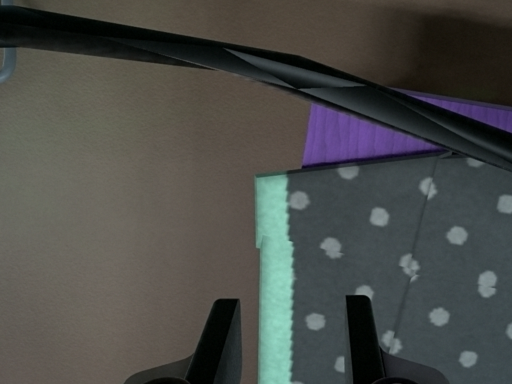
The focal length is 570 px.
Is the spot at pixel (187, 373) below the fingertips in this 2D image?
Yes.

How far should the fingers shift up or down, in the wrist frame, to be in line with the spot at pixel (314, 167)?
15mm up.

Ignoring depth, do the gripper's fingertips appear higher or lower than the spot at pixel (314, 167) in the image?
Lower.

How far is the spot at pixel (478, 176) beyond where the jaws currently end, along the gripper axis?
About 105mm.

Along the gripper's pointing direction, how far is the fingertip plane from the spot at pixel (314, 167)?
About 107mm.

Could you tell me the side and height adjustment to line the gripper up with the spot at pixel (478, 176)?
75mm right / 12mm up.

